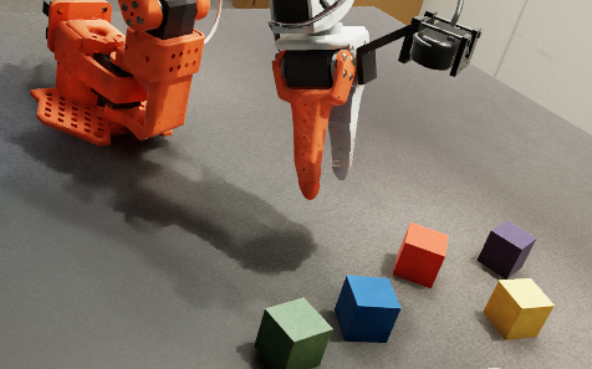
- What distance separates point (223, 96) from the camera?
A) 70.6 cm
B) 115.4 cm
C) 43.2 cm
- A) 70.6 cm
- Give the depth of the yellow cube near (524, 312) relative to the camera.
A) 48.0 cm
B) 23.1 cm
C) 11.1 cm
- A) 48.0 cm
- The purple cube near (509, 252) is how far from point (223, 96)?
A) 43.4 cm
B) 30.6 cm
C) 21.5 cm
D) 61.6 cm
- B) 30.6 cm
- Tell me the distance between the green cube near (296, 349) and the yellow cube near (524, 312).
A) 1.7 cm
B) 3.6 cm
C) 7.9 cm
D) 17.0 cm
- D) 17.0 cm
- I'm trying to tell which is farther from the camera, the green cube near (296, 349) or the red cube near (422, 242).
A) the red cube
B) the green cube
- A) the red cube
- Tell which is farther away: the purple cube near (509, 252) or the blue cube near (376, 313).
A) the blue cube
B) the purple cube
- B) the purple cube
